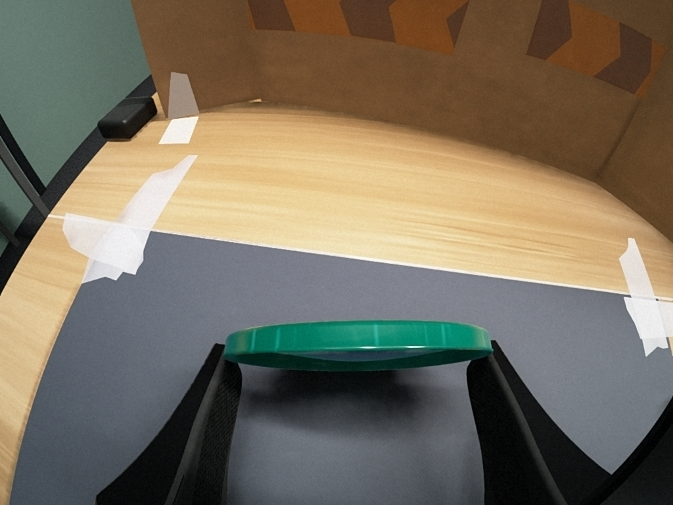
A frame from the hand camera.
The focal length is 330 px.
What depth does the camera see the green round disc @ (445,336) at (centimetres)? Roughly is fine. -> approx. 7 cm
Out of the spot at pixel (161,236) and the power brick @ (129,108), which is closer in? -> the spot at pixel (161,236)
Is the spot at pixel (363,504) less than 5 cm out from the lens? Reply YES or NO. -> NO
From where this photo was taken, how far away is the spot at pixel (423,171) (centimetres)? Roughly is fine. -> approx. 23 cm
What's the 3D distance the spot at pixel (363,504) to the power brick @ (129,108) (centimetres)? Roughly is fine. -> approx. 36 cm
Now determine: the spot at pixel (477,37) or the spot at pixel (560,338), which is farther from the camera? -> the spot at pixel (477,37)
